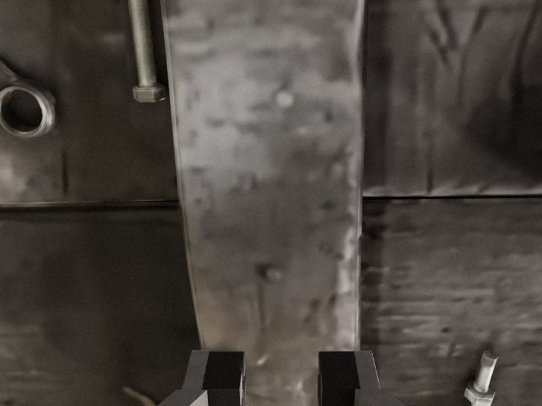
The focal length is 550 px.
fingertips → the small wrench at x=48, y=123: 129 millimetres.
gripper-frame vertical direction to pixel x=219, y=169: Up.
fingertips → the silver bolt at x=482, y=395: 140 millimetres.
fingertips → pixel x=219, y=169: 78 millimetres.
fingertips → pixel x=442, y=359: 131 millimetres.
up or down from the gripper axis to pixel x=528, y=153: Up.
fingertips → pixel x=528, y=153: 134 millimetres.
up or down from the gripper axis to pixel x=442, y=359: Down.
